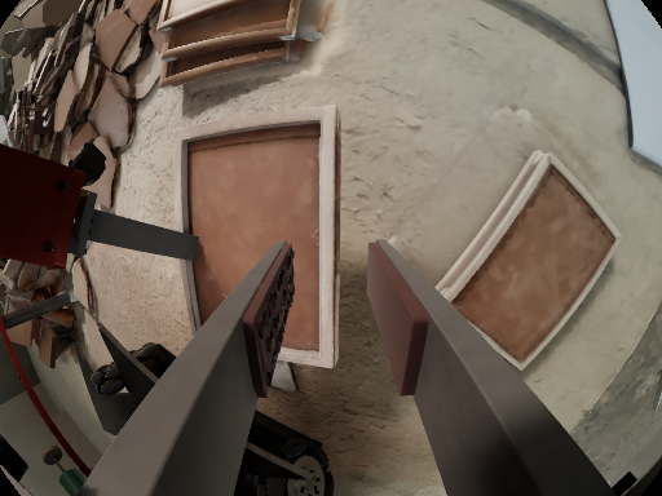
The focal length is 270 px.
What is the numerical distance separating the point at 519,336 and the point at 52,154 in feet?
2.827

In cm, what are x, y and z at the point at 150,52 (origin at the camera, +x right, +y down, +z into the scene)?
(-30.2, -32.8, 30.4)

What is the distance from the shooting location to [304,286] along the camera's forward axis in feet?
0.635

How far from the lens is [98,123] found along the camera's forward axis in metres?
0.332

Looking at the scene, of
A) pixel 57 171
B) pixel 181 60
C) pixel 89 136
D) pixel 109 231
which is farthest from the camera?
pixel 89 136

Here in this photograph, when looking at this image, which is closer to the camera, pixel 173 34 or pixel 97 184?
pixel 173 34

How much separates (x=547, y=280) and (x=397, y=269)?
244mm

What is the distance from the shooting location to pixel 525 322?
0.728ft

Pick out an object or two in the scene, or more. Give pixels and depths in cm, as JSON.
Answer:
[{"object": "stone slab", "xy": [114, 106], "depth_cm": 31.8}, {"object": "framed tile", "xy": [525, 306], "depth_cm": 22.0}]

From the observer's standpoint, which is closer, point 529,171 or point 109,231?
point 109,231

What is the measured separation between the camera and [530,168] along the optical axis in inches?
7.99

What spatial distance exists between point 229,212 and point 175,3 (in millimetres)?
332

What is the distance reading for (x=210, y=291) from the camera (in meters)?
0.215

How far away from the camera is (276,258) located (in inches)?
3.00

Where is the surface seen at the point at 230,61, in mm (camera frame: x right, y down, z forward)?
(-117, -218, 253)

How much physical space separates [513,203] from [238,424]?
26.5cm

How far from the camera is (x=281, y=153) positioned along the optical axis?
17.8cm

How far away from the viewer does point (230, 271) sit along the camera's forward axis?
0.675 feet
